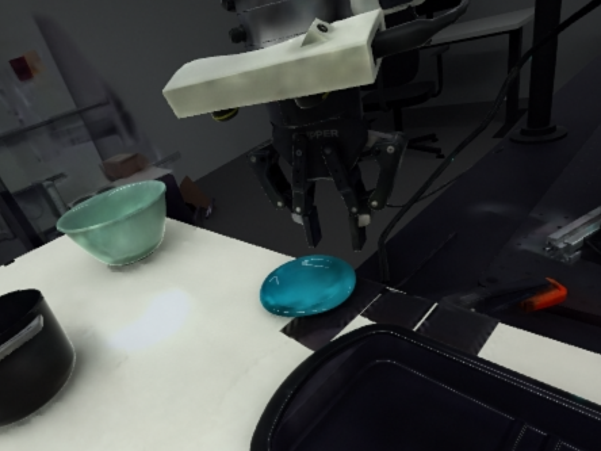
From the viewpoint of this photo, the blue plate @ (288,281) is 17.2 inches away.
The distance from the camera to the black saucepan @ (12,393) is 13.2 inches.
In reality, the large mint green bowl @ (141,224) is 5.3 inches wide.
